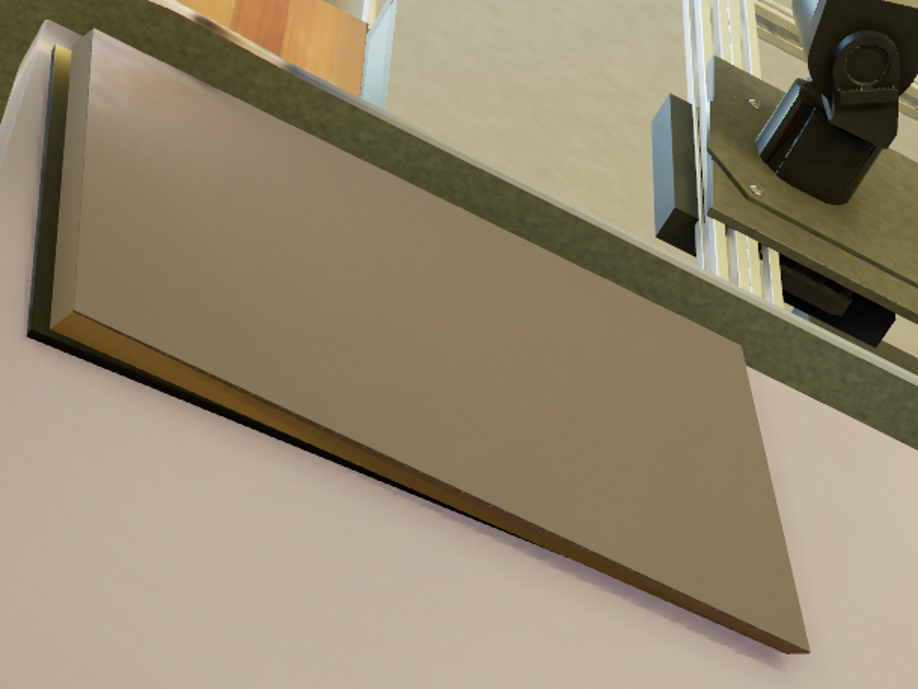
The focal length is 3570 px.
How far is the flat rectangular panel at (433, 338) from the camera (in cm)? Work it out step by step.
Physical size ≈ 31.0 cm
Edge pixels: (41, 174), (771, 479)
Apparent size = √((771 - 41)² + (479 - 174)²) = 791 px
Depth = focal length · physical size / apparent size = 3570 · 31.0 / 791 = 139.9 cm
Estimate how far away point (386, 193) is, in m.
1.44
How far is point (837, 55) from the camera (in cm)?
190.2
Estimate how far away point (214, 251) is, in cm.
132.4
